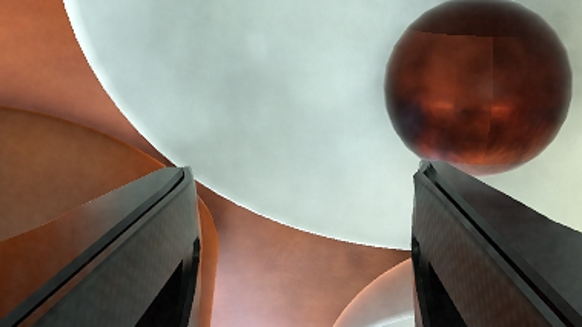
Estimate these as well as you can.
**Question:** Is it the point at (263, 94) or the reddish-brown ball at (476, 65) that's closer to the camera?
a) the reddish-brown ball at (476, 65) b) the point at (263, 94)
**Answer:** a

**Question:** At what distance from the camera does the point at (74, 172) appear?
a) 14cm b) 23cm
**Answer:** b

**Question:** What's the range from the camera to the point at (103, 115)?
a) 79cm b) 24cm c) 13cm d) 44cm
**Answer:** b

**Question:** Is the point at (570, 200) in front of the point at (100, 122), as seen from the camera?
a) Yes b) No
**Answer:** a

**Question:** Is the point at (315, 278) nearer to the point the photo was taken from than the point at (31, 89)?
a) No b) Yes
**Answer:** a

